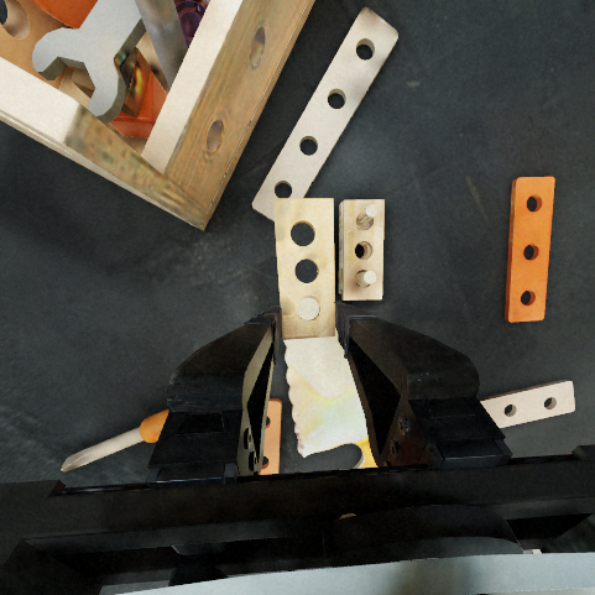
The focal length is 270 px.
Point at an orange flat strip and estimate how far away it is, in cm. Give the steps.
Position in the image: (521, 277)
Endpoints: (522, 321), (533, 176)
Size in pixels = sqrt((533 - 522)^2 + (321 - 176)^2) = 145 px
Physical size ≈ 11.0 cm
Distance = focal length * physical size / size in pixels = 270 * 11.0 / 145 = 20.5 cm
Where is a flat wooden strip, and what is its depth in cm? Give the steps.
Position in the image: (293, 165)
Endpoints: (268, 218), (382, 20)
Size in pixels = sqrt((382 - 268)^2 + (218 - 20)^2) = 228 px
Physical size ≈ 15.1 cm
Distance = focal length * physical size / size in pixels = 270 * 15.1 / 228 = 17.9 cm
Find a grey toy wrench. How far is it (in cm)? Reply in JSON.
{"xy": [119, 32], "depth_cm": 13.3}
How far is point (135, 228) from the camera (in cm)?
19.8
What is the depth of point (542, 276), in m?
0.21
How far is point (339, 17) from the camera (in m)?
0.18
